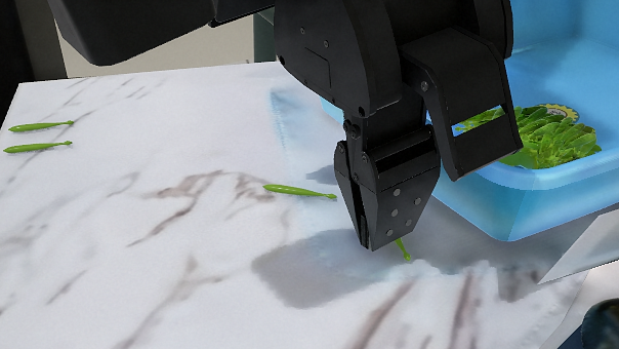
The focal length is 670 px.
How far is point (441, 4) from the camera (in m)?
0.26
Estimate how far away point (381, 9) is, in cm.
24.9
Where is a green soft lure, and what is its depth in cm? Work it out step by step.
Pixel: (277, 189)
Opposite edges: (262, 186), (336, 196)
Span in pixels = sqrt((336 - 262)^2 + (196 - 186)^2) = 75 px
Physical span: about 4.6 cm
Depth = focal length * physical span / span in pixels = 670 * 4.6 / 75 = 41.1 cm
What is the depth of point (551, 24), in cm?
56.5
